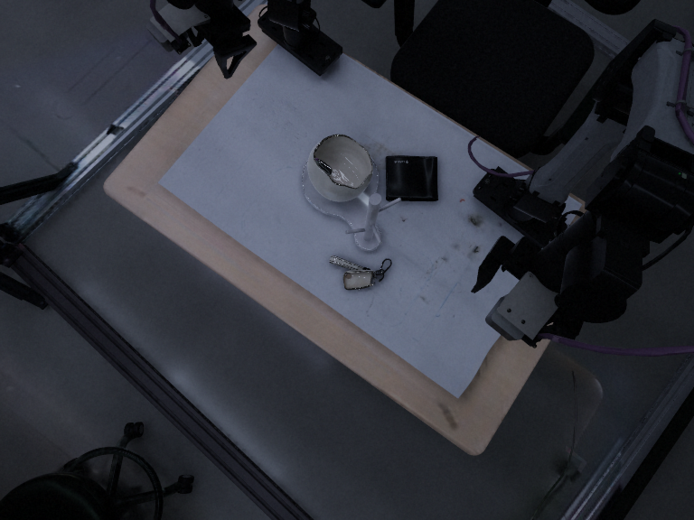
How far from the camera would you say the spot at pixel [693, 125] is?
1) 84.8 cm
2) 44.9 cm
2)
Quick one: the spot at pixel [560, 4] or the cream car key case at pixel [352, 282], which is farther out from the camera?
1) the cream car key case at pixel [352, 282]
2) the spot at pixel [560, 4]
2)
Depth to the white bowl at pixel [339, 179], please.
1) 141.1 cm
2) 68.3 cm
3) 202.9 cm
4) 98.2 cm
4)
Is the camera more than 200 cm away from the black leather wallet at pixel [401, 171]?
1) Yes
2) No
2)
Looking from the camera, how much further away is the spot at pixel [475, 48] than the spot at pixel [361, 171]?
1) 21.3 cm
2) 31.5 cm
2)
Quick sanity check: the spot at pixel [561, 10] more than 390 cm out from the camera?
1) No
2) Yes
1)
How much is the distance from the white bowl at pixel [339, 179] to the cream car key case at pixel [352, 282]?
1) 14.8 cm
2) 22.8 cm
3) 6.2 cm
4) 9.6 cm
2)
